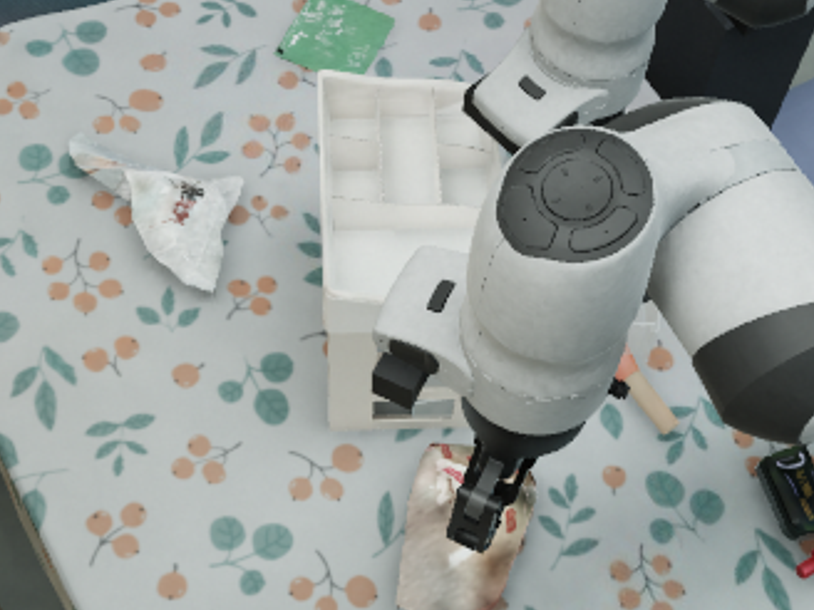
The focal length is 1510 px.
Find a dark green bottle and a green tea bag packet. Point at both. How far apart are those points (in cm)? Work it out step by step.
Dark green bottle: at (800, 484), depth ≈ 126.8 cm
Green tea bag packet: at (338, 43), depth ≈ 151.4 cm
Offset in the image plane ≈ 56.9 cm
Depth offset = 151.4 - 126.8 = 24.6 cm
Straight-line distance = √(offset in the image plane² + depth offset²) = √(56.9² + 24.6²) = 62.0 cm
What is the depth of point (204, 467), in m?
1.304
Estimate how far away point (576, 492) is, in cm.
129.7
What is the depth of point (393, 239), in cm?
118.9
